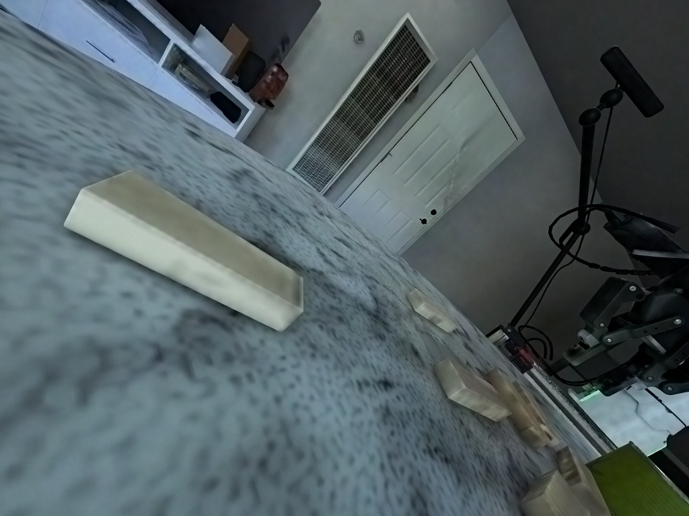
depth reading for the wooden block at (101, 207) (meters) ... 0.07
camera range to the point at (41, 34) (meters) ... 0.14
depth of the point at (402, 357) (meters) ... 0.18
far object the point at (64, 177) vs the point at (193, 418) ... point at (64, 177)
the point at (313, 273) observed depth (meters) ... 0.17
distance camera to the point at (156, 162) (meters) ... 0.13
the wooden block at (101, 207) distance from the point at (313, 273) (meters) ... 0.11
